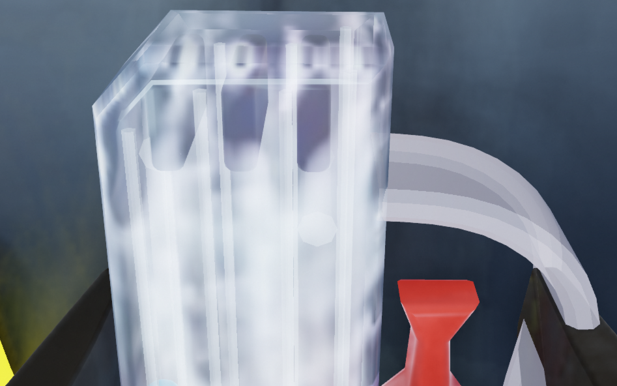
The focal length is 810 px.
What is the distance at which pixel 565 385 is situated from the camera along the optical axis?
86 millimetres

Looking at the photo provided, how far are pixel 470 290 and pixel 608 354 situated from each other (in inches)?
0.70

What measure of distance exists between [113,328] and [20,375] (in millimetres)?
14

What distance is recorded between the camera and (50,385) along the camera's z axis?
0.08m

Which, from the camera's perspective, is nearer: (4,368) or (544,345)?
(544,345)

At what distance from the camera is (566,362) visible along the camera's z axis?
0.09 m

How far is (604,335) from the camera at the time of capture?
0.09 metres

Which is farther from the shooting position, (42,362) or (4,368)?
(4,368)

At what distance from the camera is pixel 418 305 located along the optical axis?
0.09m

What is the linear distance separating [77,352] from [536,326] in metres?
0.05

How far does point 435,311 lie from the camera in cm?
9.1

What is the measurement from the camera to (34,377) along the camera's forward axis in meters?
0.08

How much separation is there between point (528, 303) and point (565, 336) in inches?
0.65

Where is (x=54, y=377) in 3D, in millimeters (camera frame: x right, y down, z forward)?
(-25, 18, 80)

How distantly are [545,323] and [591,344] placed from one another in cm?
1.1

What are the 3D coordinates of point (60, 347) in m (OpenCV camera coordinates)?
(-0.025, 0.016, 0.084)

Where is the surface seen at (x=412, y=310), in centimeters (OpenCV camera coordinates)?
(1.2, 1.3, 9.2)

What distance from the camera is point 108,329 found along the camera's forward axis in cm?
9.1

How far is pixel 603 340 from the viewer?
0.276 ft
